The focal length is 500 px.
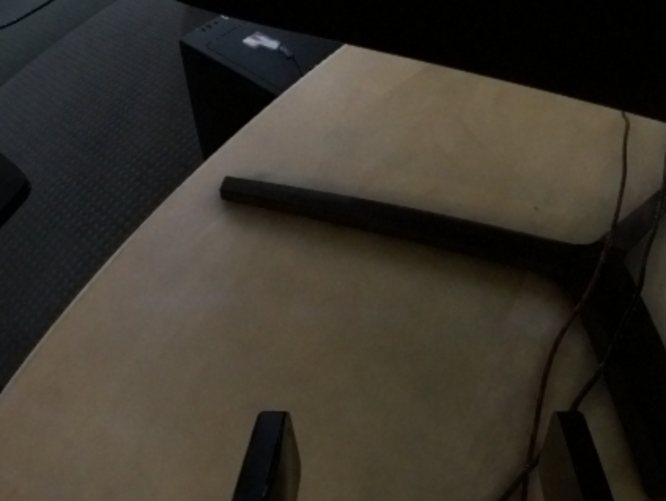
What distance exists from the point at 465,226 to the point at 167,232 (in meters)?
0.212

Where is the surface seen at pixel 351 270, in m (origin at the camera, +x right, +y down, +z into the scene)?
(0.013, 0.013, 0.337)

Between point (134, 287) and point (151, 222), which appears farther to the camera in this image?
point (151, 222)

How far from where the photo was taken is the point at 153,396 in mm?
288

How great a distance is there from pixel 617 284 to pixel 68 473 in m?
0.392

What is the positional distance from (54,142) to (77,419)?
141.8 cm

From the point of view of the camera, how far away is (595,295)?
12.20 inches

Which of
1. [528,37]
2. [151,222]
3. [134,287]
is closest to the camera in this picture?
[528,37]

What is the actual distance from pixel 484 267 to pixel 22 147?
1.584 metres

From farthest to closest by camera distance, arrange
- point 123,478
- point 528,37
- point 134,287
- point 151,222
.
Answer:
point 151,222
point 134,287
point 123,478
point 528,37

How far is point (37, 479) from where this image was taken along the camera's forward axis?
255 millimetres

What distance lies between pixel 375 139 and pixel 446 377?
0.662 ft

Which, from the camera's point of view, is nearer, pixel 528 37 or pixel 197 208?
pixel 528 37

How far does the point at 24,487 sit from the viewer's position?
0.824ft

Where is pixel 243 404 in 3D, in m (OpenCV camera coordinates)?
(-0.056, 0.091, 0.288)

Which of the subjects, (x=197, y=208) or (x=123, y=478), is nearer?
(x=123, y=478)

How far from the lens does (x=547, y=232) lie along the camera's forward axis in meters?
0.361

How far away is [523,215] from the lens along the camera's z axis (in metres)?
0.369

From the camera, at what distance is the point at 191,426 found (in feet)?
0.916

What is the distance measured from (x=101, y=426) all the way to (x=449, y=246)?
261 millimetres

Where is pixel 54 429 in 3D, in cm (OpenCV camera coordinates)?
(-18.3, 10.8, 27.2)

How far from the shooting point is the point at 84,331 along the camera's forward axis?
1.008ft

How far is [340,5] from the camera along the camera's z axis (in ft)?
0.787
